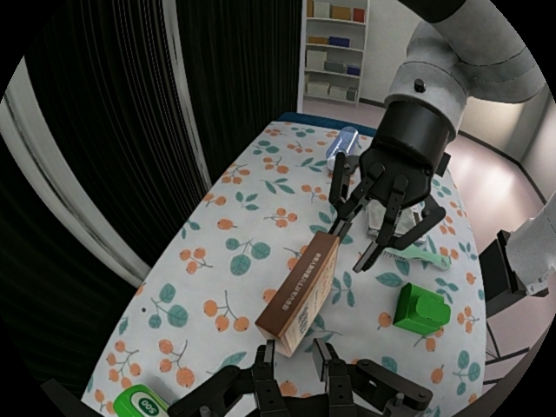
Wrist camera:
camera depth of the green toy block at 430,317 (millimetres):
172
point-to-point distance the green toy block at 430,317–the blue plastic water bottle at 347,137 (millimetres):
421
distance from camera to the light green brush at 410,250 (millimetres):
283
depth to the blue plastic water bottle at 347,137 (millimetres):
463
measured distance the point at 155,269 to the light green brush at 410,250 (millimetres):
420
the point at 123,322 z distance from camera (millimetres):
218
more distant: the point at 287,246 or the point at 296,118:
point at 296,118
